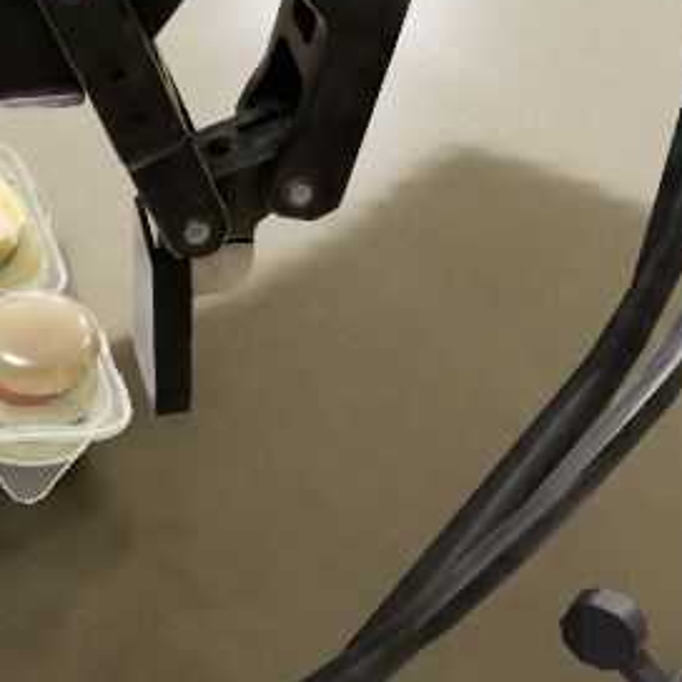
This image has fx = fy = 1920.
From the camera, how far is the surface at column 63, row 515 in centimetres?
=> ~35.9 centimeters.
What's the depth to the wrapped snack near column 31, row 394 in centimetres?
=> ~34.9 centimeters.
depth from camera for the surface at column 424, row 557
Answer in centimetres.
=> ~22.7 centimeters.
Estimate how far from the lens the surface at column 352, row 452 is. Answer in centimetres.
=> ~37.7 centimeters.
